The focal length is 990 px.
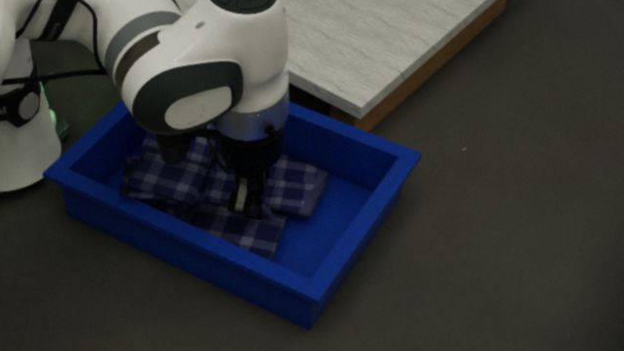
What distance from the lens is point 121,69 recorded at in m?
0.944

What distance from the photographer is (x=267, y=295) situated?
44.34 inches

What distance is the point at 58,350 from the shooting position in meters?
1.088

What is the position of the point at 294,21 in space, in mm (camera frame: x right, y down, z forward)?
(-26, -216, 1401)

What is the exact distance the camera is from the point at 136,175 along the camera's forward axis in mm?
1161

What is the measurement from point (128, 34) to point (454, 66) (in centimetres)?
67.7

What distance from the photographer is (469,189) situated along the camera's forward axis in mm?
1314

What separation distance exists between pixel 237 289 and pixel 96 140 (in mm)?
265

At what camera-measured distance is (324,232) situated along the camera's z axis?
1236mm

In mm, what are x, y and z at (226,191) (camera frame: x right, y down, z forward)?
(-109, 20, 1265)

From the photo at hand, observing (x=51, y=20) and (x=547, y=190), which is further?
(x=547, y=190)

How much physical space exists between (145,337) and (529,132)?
62.3 centimetres

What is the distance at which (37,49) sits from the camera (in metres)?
1.479

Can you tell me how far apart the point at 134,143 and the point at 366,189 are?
315 millimetres

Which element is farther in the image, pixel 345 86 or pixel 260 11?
pixel 345 86

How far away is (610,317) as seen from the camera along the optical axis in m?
1.172

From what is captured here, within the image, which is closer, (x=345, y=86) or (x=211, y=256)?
(x=211, y=256)
